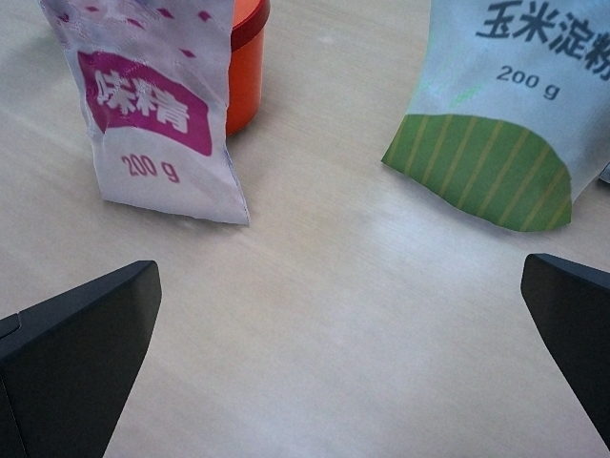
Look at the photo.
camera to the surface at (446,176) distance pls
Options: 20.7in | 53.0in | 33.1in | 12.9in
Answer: 12.9in
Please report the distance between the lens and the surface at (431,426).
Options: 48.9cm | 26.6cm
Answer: 26.6cm
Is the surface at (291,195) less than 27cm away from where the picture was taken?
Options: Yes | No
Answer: No
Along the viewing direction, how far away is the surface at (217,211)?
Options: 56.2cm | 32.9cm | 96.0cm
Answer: 32.9cm
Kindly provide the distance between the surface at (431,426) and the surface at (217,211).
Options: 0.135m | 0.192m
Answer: 0.192m
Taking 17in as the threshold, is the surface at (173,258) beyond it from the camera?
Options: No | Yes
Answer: No
